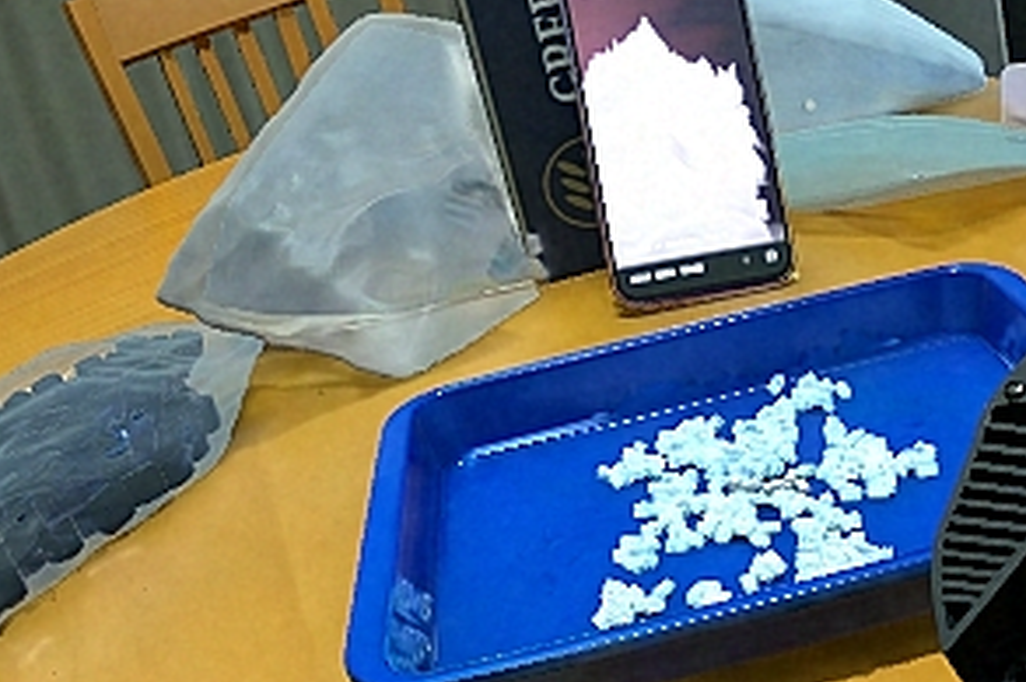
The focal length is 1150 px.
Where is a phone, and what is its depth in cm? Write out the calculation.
Pixel: (684, 127)
Opposite edges: (582, 134), (766, 100)
Size in the image = √((766 - 582)² + (134 - 100)²) = 187 px
Actual size ≈ 7.8 cm
Depth = focal length × actual size / size in the image = 1150 × 7.8 / 187 = 48.0 cm
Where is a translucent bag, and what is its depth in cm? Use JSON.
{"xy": [390, 232], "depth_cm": 48.9}
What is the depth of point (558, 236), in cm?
51.7
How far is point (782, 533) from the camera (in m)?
0.307
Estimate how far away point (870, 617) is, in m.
0.260
